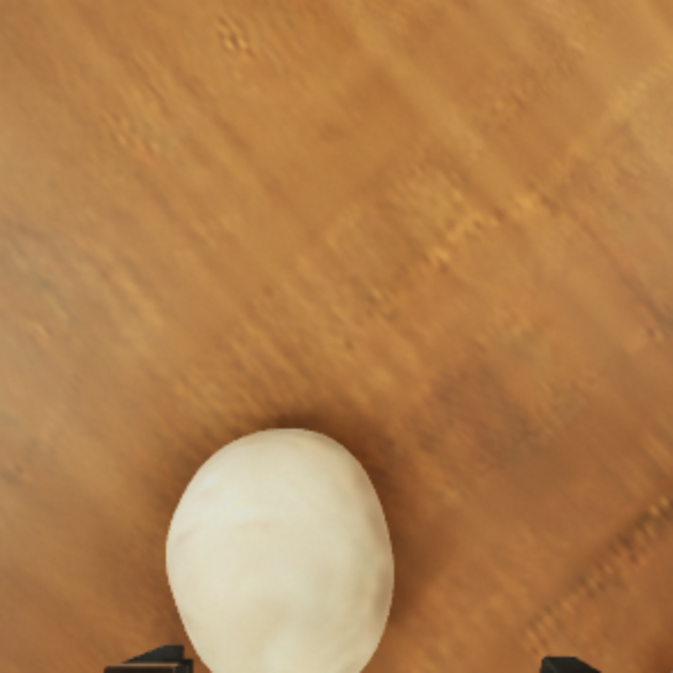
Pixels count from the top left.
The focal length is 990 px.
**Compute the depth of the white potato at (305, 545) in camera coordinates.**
0.182 m

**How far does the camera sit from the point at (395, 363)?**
0.211 m

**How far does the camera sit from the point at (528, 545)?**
0.216 m

